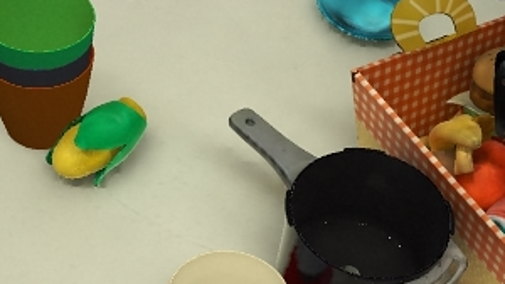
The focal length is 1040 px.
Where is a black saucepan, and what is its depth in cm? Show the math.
Location: (386, 232)
Edge pixels: (282, 229), (430, 181)
Span in the image = sqrt((430 - 282)**2 + (229 - 181)**2) = 156 px
True span ~ 11.4 cm
Distance = focal length * true span / span in the image = 1040 * 11.4 / 156 = 76.0 cm
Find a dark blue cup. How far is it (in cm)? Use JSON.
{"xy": [63, 73], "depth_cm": 72.0}
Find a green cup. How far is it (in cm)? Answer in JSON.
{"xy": [10, 36], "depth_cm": 75.9}
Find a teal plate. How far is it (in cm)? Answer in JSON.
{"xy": [364, 0], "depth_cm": 97.6}
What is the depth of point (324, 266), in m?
0.676
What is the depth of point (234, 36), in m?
0.913
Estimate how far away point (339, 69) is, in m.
0.913
